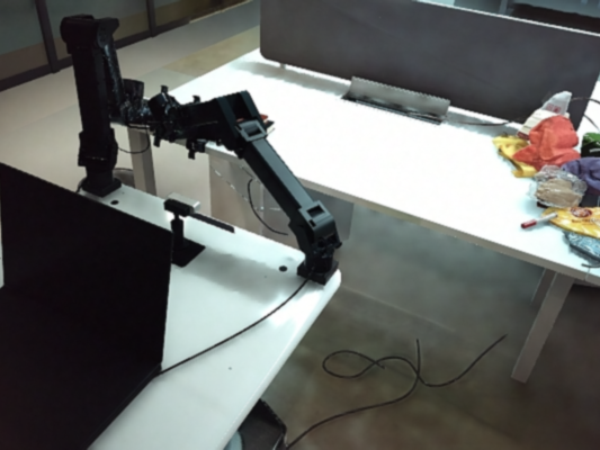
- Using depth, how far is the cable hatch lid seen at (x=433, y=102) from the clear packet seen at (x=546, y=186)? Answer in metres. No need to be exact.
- Around 0.6 meters.
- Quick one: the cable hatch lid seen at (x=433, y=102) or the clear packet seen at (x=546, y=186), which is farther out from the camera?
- It's the cable hatch lid.
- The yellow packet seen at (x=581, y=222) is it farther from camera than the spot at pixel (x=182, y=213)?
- Yep
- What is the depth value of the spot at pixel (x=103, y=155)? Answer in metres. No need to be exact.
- About 1.3 meters from the camera.
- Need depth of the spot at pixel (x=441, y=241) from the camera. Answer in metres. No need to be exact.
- It's about 2.6 meters away.
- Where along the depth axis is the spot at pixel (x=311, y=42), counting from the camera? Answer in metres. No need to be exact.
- Roughly 2.0 meters.
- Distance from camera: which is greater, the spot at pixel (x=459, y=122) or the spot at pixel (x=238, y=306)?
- The spot at pixel (x=459, y=122), I'd say.
